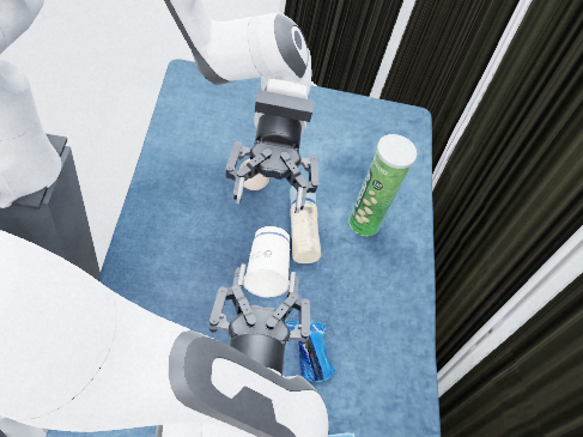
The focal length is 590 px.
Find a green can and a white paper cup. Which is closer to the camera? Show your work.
Green can: at (375, 210), depth ≈ 113.5 cm
White paper cup: at (277, 241), depth ≈ 87.2 cm
Comparison: 87.2 < 113.5
Answer: white paper cup
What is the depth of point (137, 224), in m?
1.108
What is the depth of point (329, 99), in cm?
140.3
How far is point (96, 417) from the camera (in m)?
0.426
